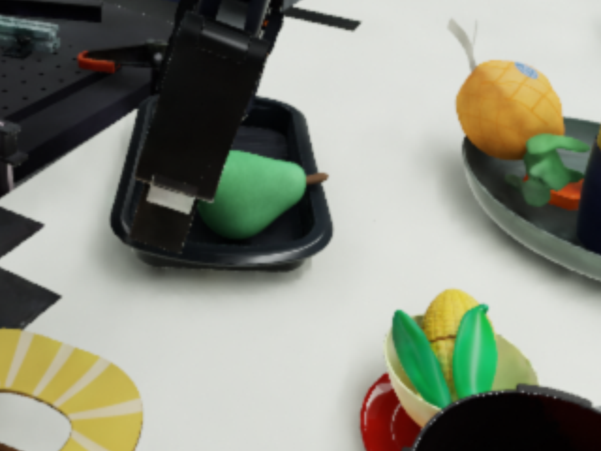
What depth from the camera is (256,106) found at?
622mm

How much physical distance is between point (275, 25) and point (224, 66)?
0.178 feet

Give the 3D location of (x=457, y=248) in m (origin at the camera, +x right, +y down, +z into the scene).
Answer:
(0.121, 0.016, 0.522)

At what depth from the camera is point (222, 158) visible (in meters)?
0.203

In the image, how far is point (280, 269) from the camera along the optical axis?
0.464 m

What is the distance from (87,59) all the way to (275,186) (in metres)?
0.320

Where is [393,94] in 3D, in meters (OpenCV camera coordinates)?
(0.105, -0.151, 0.746)

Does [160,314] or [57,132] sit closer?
[160,314]

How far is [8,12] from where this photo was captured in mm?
797

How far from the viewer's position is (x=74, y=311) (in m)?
0.414

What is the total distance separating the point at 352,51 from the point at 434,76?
112mm

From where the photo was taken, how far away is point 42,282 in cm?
42.9

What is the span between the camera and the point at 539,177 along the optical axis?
1.741 ft

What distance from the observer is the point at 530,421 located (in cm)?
30.1

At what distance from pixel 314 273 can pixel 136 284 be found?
12.5 cm

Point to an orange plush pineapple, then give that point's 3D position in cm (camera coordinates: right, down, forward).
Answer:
(504,117), at (16.6, -9.0, 54.2)
